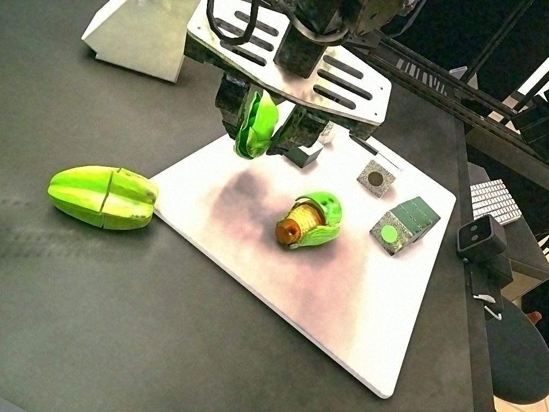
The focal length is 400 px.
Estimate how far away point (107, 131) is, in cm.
38.9
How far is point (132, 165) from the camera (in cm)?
37.2
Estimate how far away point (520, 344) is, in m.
0.869
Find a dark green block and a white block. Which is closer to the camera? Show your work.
Dark green block: pixel (396, 223), depth ≈ 40.5 cm
White block: pixel (371, 175), depth ≈ 47.6 cm
Compare the depths: 40.5 < 47.6
Closer: dark green block
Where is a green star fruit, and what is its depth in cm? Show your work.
Position in the image: (143, 193)
Edges: (122, 229), (138, 174)
Size in the image = √((138 − 122)² + (229 − 174)²) = 57 px
True size ≈ 4.5 cm
Distance = focal length × true size / size in the image = 400 × 4.5 / 57 = 31.6 cm
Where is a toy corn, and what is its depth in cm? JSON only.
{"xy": [326, 203], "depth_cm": 36.1}
